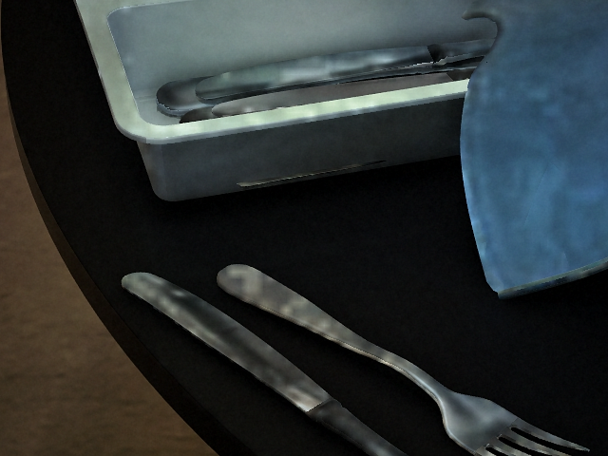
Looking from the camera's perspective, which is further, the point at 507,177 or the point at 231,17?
the point at 231,17

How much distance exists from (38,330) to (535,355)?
46.62 inches

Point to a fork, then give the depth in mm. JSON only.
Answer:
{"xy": [469, 417], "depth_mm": 748}

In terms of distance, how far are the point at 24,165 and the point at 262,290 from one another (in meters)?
0.144

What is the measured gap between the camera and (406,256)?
32.48 inches

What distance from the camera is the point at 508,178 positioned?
2.672ft

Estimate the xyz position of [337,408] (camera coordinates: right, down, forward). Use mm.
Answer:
(12, 63, 748)

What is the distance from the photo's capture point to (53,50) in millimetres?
943

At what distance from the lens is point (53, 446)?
1798 millimetres

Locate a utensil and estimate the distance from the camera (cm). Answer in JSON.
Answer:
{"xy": [402, 57], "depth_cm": 91.6}

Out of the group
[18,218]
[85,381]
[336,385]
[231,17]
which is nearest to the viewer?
[336,385]

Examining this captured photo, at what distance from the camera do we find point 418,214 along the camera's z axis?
84.6cm

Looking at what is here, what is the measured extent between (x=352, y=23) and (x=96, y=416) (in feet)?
3.168

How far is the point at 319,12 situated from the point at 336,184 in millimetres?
86

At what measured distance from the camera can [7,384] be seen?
6.106ft

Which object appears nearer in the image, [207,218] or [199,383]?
[199,383]

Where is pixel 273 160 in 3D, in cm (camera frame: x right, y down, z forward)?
(-1.2, -2.6, 84.3)

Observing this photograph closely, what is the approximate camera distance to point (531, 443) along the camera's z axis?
73.7 centimetres

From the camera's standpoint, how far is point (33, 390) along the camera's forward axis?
6.083 ft
